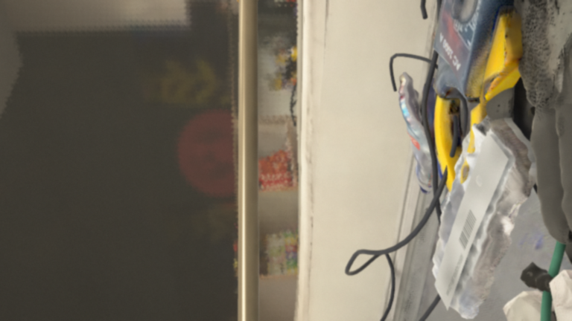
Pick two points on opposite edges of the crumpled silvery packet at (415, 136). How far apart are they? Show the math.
Physical size ≈ 11.1 cm
Opposite edges: (403, 72), (427, 194)
Size in the image = √((427 - 403)² + (194 - 72)²) = 124 px
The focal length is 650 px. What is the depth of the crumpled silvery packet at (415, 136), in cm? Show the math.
Distance from the camera = focal length × physical size / size in the image = 650 × 11.1 / 124 = 58.2 cm
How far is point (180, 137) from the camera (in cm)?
81.0
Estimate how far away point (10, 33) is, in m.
0.700
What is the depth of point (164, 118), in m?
0.789
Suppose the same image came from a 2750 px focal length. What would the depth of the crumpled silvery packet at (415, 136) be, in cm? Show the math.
Distance from the camera = focal length × physical size / size in the image = 2750 × 11.1 / 124 = 246.2 cm
